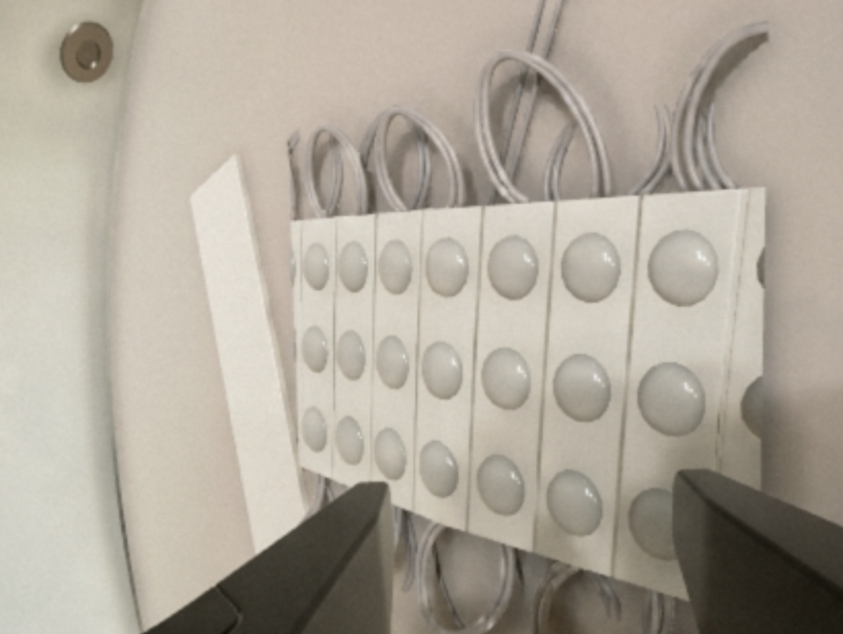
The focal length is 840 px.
Tell me the end-effector-frame translation to pixel 3,591.
Options: 20.3cm left, 15.7cm up, 21.5cm forward | 20.3cm right, 15.7cm down, 21.5cm forward | 20.3cm right, 15.7cm up, 21.5cm forward | 20.3cm left, 15.7cm down, 21.5cm forward
20.3cm left, 15.7cm down, 21.5cm forward
What is the remaining forward travel for the fingers to reach the white strip at 241,315?
Options: 11.8cm | 18.1cm
18.1cm
How far forward, along the gripper's axis, is the white domed sheet at 508,408 from the tips of the jaws?
Options: 11.6cm | 5.1cm | 7.7cm | 17.5cm
7.7cm
Please report the left/right offset of the white strip at 241,315 from the gripper.
Options: 8.2cm left | 8.2cm right
8.2cm left
How far back from the lens is pixel 406,75?
Options: 32.7cm | 21.9cm | 48.7cm
21.9cm
Is the separation between pixel 525,182 and the tool tip below 20cm?
Options: No | Yes
Yes
left or right for pixel 406,75
Options: left | right
left
